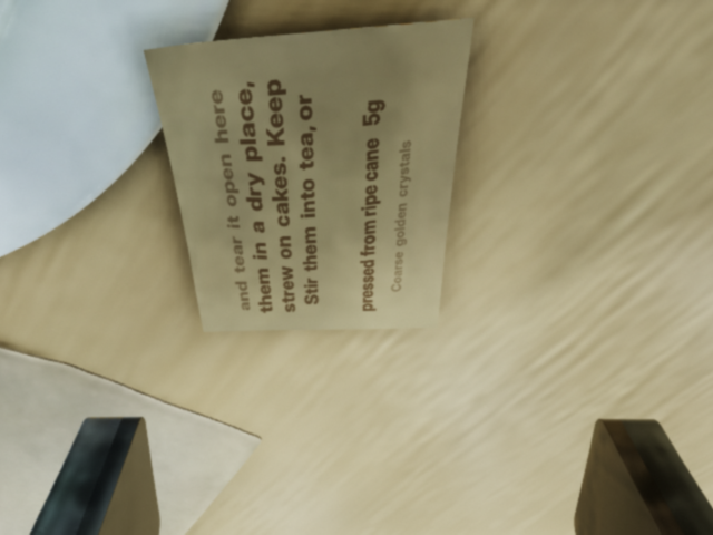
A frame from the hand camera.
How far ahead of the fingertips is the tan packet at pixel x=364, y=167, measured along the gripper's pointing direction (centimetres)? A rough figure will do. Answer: Something like 3 cm.
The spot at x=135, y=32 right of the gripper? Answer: Nope
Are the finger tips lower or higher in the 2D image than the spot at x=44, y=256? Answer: The finger tips are lower in the 2D image.
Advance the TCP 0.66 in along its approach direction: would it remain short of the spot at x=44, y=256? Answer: Yep
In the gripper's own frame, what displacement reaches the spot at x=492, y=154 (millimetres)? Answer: The fingertips will meet the spot at x=492, y=154 after a gripper-frame move of 22 mm to the right, 33 mm up and 33 mm forward.
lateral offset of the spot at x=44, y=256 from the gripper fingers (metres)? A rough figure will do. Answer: Probably 0.06 m to the left.
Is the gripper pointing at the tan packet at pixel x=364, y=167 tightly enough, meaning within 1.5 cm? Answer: Nope
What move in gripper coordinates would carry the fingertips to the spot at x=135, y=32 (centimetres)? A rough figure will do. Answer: Shift 3 cm to the left, 5 cm up and 2 cm forward.
